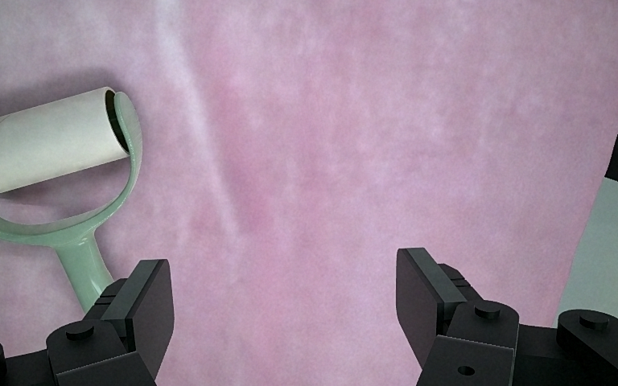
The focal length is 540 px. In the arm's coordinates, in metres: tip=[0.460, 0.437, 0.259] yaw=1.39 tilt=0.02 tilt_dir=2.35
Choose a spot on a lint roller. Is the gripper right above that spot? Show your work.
Lint roller: at (108, 123)
Going straight down, the gripper lands at: (274, 155)
Gap right in the picture: about -0.096 m
Gap up in the picture: about 0.030 m
Picture right, in the arm's axes = (cos(yaw), sin(yaw)) = (cos(1.39), sin(1.39)) = (0.180, 0.984)
Picture up, in the arm's axes = (-sin(yaw), cos(yaw)) = (-0.984, 0.180)
Move = gap right * picture right + gap up * picture up = -0.096 * (0.180, 0.984) + 0.030 * (-0.984, 0.180) = (-0.047, -0.089) m
Target = tip + move = (0.460, 0.437) + (-0.047, -0.089) = (0.413, 0.348) m
Length of the move = sqrt((-0.047)^2 + (-0.089)^2) = 0.101 m
Lined up (within 0.02 m)? 0.101 >= 0.02, so no
